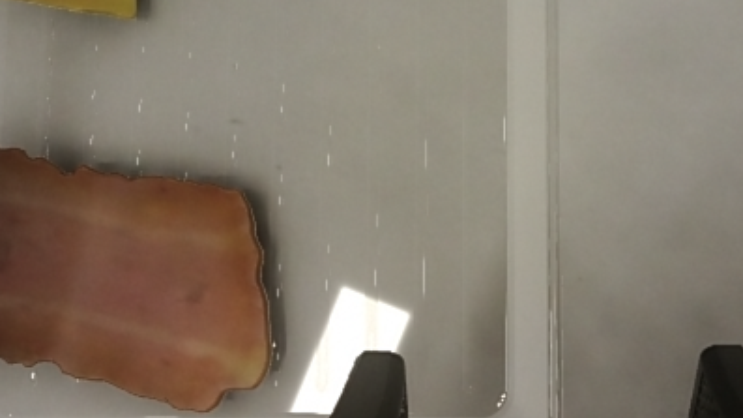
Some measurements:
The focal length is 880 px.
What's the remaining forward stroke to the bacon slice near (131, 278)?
0.064 meters
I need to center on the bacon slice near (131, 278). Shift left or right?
Left
